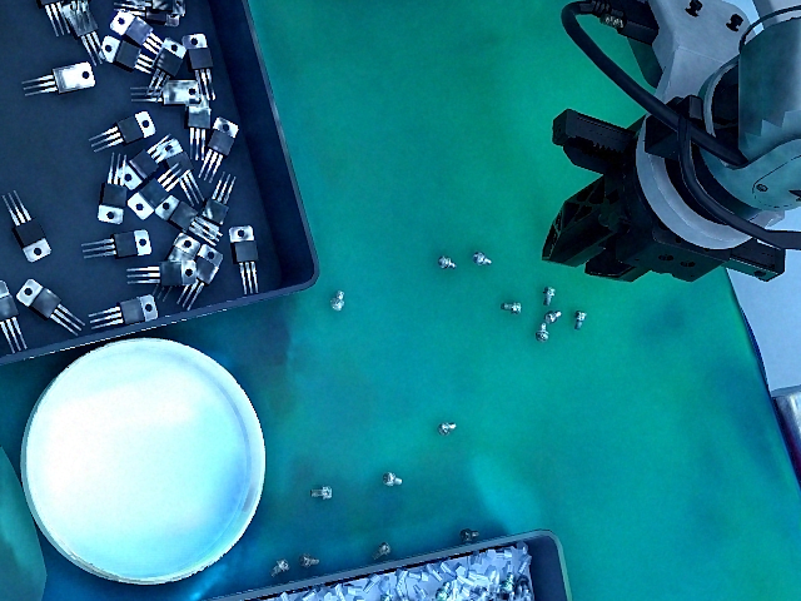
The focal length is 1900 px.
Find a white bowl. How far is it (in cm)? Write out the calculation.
Position in the image: (148, 435)
Opposite edges: (142, 338), (142, 584)
Size in the image = 584 - 338 = 246 px
Actual size ≈ 9.9 cm
Distance = focal length · actual size / size in the image = 1900 · 9.9 / 246 = 76.5 cm
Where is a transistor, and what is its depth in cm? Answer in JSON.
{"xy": [170, 97], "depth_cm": 78.7}
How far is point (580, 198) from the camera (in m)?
0.789
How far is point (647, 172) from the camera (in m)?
0.727
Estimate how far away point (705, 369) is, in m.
0.880
